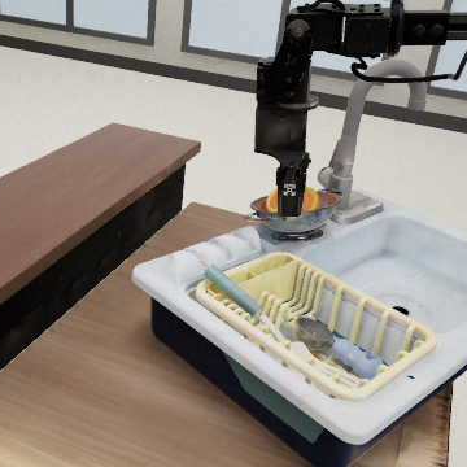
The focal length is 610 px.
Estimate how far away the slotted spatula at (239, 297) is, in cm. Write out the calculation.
Real span: about 10.3 cm
Endpoints: (197, 259), (282, 335)
Span in pixels = sqrt((282 - 197)^2 + (335 - 259)^2) = 114 px
Distance from the camera = focal length * real span / span in pixels = 610 * 10.3 / 114 = 55.1 cm
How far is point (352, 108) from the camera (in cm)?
68.0
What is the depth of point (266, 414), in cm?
51.0
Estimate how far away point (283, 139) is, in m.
0.558
